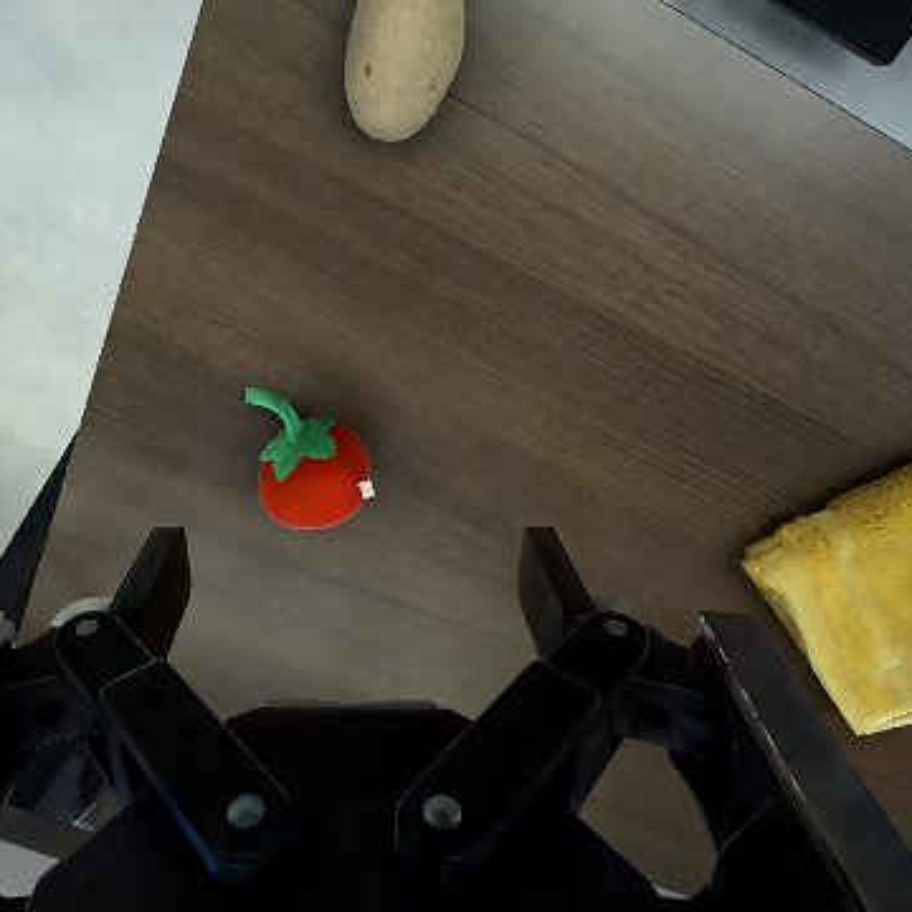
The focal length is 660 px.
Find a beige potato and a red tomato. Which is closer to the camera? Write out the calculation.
Beige potato: at (429, 44), depth ≈ 22.3 cm
Red tomato: at (338, 477), depth ≈ 29.0 cm
Depths: 22.3 < 29.0
Closer to the camera: beige potato
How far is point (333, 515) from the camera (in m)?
0.30
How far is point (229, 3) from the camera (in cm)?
25.0
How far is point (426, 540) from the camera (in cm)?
35.8
